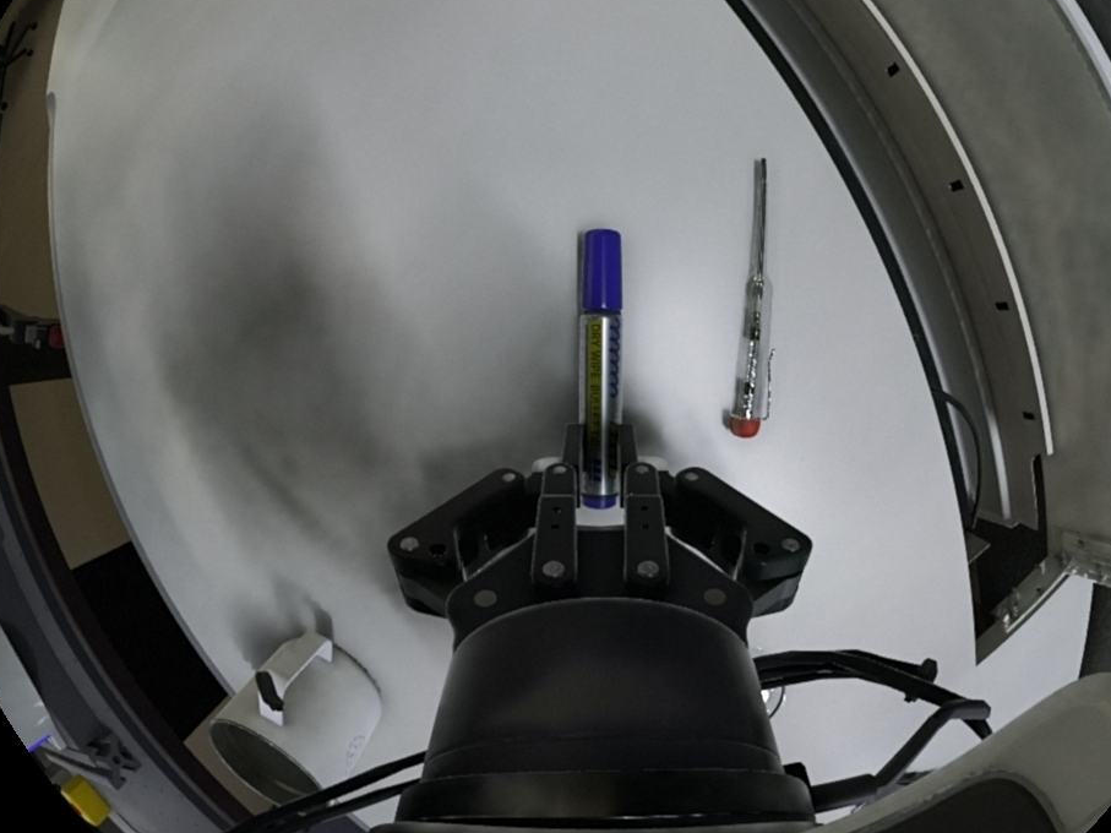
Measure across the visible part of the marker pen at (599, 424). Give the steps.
Physical size ≈ 9.2 cm
Edges: (598, 509), (602, 308)
Size in pixels = √((602 - 598)² + (509 - 308)²) = 201 px
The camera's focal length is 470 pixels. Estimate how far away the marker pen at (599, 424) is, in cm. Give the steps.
Distance from the camera = focal length × physical size / size in pixels = 470 × 9.2 / 201 = 21.5 cm
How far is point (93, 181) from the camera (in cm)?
21.7
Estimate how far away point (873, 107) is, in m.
0.297
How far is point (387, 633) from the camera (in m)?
0.236
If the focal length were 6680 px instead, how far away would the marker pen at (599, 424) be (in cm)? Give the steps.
Distance from the camera = focal length × physical size / size in pixels = 6680 × 9.2 / 201 = 305.8 cm
